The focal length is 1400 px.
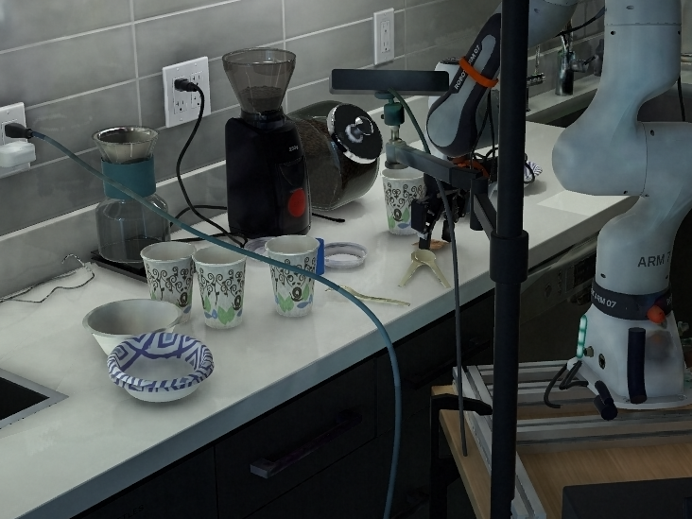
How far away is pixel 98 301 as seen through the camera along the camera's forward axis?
7.680 ft

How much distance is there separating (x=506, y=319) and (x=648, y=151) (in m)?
0.421

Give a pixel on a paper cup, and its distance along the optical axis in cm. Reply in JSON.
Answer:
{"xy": [218, 278], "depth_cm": 218.1}

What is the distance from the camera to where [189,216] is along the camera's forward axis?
105.29 inches

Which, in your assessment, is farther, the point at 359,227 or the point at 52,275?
the point at 359,227

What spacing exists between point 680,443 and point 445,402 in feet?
1.151

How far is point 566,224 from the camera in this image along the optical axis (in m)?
2.657

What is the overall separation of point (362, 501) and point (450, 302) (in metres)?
0.364

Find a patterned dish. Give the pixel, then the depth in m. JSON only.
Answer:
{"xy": [144, 395], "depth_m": 1.967}

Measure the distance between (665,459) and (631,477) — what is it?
0.254 ft

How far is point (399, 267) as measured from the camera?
2.464 metres

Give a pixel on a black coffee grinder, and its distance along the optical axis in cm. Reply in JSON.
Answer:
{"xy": [256, 204], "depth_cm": 257.3}

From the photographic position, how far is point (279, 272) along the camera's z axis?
2232mm

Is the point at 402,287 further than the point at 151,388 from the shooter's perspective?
Yes

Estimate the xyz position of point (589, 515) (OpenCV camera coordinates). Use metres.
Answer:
(0.296, 0.312, 1.699)

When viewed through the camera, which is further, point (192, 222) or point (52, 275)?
point (192, 222)

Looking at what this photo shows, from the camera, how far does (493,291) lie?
248.1cm

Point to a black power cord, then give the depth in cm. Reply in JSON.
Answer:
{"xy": [190, 139], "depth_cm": 251.7}

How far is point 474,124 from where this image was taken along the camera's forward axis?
2.276 meters

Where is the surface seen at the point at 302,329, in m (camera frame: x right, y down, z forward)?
(-0.070, 0.111, 2.216)

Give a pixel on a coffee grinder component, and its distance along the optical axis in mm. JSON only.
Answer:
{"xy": [277, 57], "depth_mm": 2505}

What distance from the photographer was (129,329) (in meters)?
2.194
